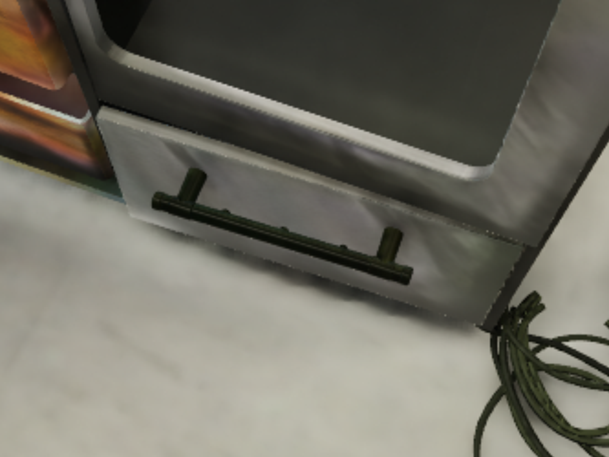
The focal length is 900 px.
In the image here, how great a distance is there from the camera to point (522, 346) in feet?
2.611

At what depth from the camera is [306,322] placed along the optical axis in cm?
82.4

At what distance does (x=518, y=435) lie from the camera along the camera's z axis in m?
0.779

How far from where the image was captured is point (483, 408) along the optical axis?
0.790 meters

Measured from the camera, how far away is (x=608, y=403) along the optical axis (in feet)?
2.599

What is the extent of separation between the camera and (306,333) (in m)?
0.820

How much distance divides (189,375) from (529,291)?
326 millimetres

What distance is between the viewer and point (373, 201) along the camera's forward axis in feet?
2.148

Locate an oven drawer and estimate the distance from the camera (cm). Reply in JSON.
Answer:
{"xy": [350, 234], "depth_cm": 71.3}

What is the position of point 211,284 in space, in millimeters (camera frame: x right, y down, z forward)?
(-86, 53, 840)

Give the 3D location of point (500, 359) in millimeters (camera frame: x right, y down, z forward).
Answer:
(177, 119, 800)

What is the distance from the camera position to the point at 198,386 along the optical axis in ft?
2.617
